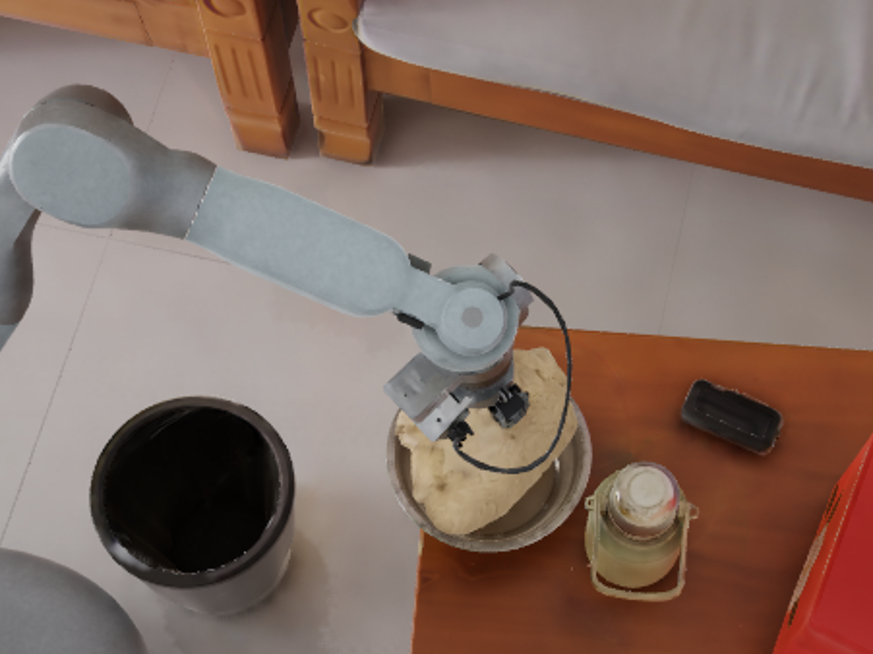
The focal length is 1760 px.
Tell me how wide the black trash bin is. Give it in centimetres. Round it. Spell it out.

Twenty-four centimetres.

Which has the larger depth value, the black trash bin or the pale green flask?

The black trash bin.

